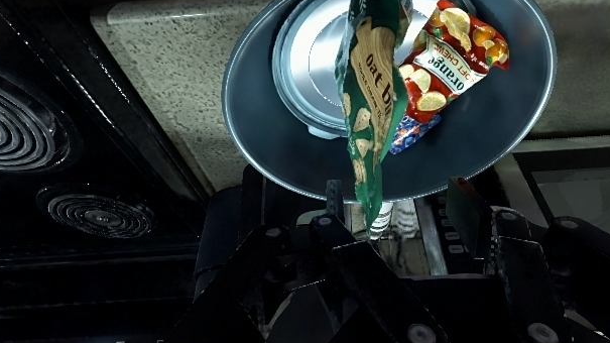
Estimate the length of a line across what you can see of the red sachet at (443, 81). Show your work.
True size ≈ 13.2 cm
Endpoints: (418, 122), (481, 21)
Size in the image = √((481 − 418)² + (122 − 21)²) = 119 px
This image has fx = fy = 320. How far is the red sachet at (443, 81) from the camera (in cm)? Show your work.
Depth = focal length × true size ÷ size in the image = 320 × 13.2 ÷ 119 = 35.5 cm
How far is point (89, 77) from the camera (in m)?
0.350
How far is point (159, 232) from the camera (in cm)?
62.0
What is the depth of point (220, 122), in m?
0.473
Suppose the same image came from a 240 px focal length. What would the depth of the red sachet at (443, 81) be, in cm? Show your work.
Depth = focal length × true size ÷ size in the image = 240 × 13.2 ÷ 119 = 26.6 cm
